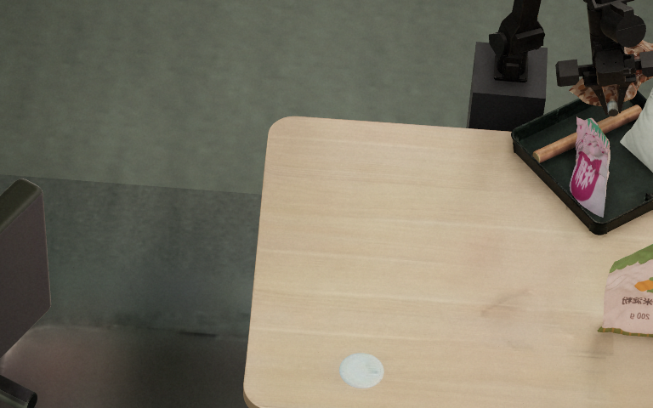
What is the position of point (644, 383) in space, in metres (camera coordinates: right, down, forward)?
(0.550, 0.310, 4.249)

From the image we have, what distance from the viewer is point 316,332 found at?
429.8 centimetres

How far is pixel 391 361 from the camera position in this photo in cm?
426.1

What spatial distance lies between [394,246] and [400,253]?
20mm

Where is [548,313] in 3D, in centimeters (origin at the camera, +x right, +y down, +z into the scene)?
(39.3, 19.3, 434.7)

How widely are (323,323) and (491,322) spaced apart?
0.29 meters

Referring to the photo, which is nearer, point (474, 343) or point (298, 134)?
point (474, 343)

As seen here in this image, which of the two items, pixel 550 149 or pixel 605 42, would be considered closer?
pixel 605 42

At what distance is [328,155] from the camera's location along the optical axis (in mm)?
4582

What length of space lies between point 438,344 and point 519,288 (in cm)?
19.9

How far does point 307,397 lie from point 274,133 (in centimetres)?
62.5

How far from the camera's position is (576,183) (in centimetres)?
451.6

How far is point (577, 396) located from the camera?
4.22m

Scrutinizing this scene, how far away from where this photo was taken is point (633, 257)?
4147 millimetres

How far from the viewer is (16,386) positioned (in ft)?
16.38

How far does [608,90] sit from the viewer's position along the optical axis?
4.35 metres

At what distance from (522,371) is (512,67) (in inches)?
27.78

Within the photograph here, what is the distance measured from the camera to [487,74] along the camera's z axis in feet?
15.56

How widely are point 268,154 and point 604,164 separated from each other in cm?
62.7

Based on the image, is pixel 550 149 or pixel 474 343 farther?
pixel 550 149

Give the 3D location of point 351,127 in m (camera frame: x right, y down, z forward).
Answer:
(0.047, -0.143, 4.632)
